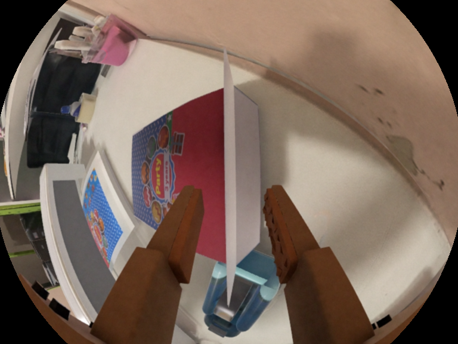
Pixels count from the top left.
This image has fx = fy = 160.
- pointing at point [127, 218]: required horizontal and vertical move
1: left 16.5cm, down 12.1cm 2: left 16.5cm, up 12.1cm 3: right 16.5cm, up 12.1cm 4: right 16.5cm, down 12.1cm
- 1: left 16.5cm, down 12.1cm
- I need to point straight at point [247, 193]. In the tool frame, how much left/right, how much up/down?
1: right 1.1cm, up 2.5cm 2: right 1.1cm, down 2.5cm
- 2: right 1.1cm, down 2.5cm
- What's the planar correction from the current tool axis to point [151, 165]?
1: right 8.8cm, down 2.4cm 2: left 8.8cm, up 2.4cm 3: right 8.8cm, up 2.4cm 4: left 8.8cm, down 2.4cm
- 4: left 8.8cm, down 2.4cm
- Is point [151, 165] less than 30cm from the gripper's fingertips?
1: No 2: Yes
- 2: Yes
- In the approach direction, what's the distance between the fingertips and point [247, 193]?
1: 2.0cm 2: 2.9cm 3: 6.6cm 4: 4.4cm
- 4: 4.4cm
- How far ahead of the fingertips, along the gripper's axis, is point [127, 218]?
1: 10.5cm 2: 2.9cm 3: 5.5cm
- 1: 10.5cm
